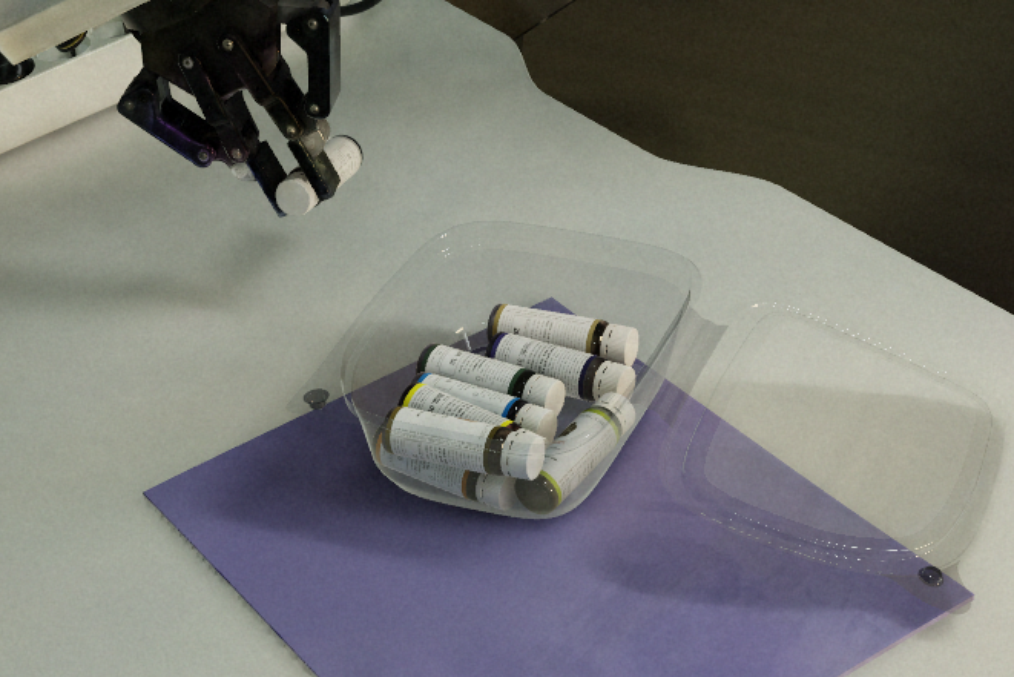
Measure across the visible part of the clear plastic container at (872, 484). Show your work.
True size ≈ 32.9 cm
Edges: (346, 330), (1003, 473)
Size in the image = √((1003 − 346)² + (473 − 330)²) = 672 px
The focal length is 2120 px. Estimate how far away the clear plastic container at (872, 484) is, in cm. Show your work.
Depth = focal length × true size / size in the image = 2120 × 32.9 / 672 = 103.8 cm
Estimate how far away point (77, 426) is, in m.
1.138
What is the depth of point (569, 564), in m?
1.002
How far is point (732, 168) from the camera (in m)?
2.685
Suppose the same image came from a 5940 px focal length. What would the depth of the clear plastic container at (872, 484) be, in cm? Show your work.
Depth = focal length × true size / size in the image = 5940 × 32.9 / 672 = 290.8 cm
